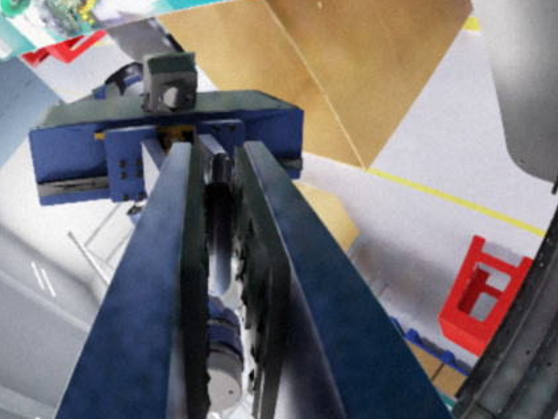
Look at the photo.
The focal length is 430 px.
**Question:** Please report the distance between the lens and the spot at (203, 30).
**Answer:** 90.5cm

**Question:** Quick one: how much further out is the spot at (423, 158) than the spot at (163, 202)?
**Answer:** 176.0cm

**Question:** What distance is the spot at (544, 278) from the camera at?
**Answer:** 58.3cm

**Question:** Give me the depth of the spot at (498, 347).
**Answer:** 54.6cm

